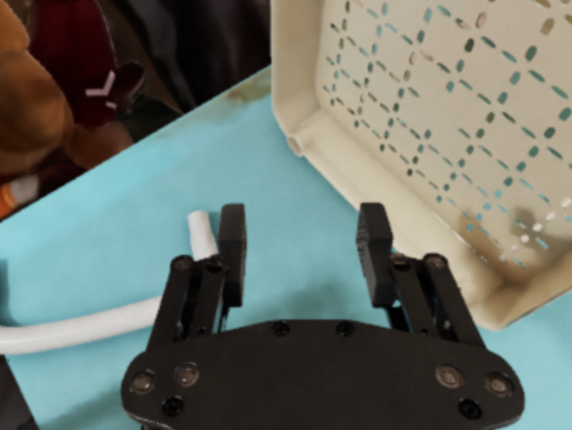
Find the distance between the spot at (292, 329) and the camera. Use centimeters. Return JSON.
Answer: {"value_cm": 12.1}
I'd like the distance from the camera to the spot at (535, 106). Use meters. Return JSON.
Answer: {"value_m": 0.266}
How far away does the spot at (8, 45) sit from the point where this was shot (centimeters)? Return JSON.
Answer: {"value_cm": 50.2}
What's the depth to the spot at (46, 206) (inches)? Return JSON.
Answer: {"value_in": 16.6}
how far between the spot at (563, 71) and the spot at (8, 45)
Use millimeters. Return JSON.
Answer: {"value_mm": 522}
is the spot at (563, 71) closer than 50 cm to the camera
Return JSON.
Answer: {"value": true}
